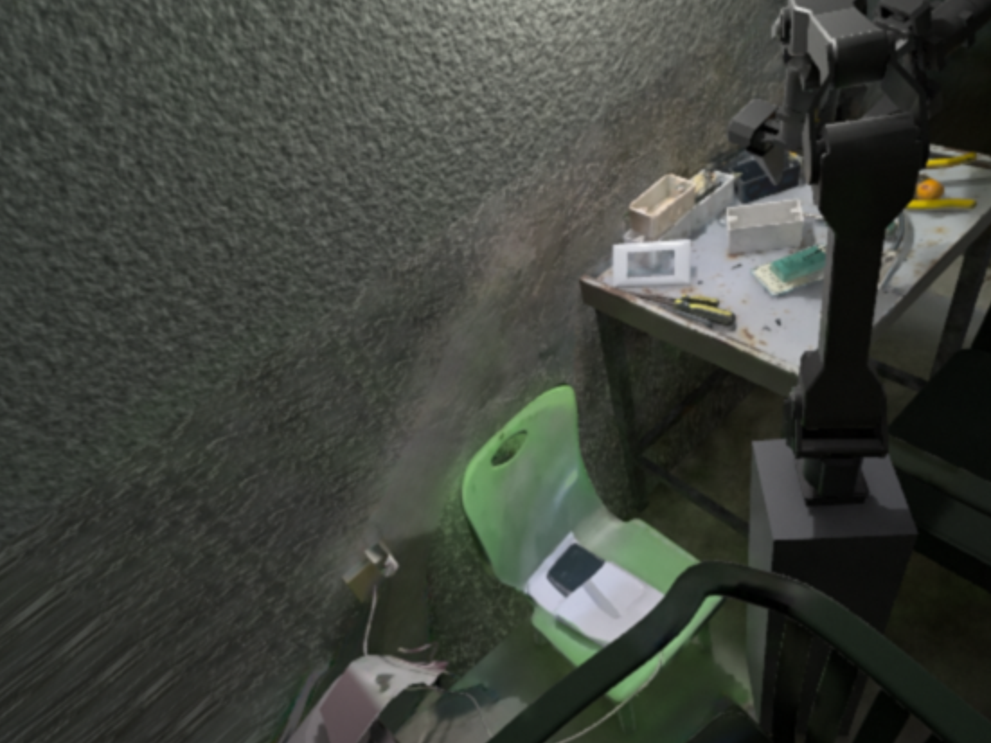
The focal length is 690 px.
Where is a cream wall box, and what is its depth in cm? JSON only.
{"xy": [680, 191], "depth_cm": 113.1}
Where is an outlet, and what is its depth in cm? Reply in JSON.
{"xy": [786, 276], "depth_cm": 100.3}
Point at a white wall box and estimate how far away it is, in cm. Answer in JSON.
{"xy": [786, 231], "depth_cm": 104.9}
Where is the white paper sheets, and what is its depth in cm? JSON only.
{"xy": [587, 603], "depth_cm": 118.2}
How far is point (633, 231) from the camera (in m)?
1.140
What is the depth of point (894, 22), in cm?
84.9
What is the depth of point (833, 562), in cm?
78.2
